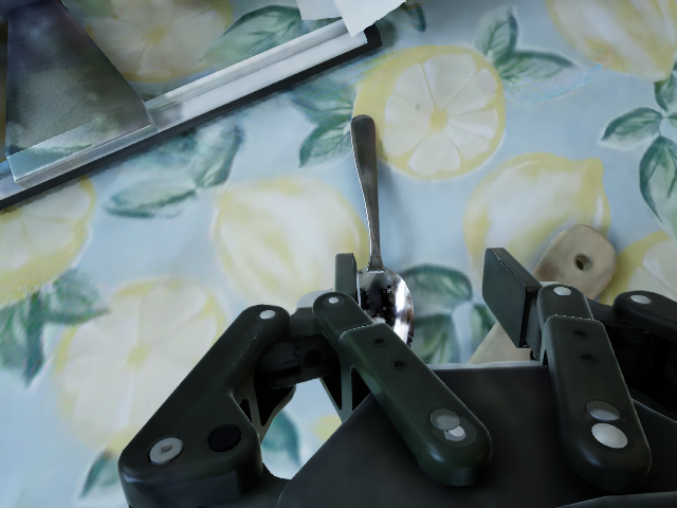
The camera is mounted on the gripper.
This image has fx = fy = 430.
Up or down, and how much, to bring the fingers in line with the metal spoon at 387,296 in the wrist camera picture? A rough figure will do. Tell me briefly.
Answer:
I'd say 2 centimeters down.
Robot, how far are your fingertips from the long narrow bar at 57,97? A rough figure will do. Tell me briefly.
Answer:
I estimate 18 centimeters.
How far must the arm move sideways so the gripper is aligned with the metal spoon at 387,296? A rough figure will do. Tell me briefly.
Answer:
About 1 centimeter to the left.
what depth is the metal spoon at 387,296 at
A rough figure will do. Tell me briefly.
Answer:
Its depth is about 19 centimeters.
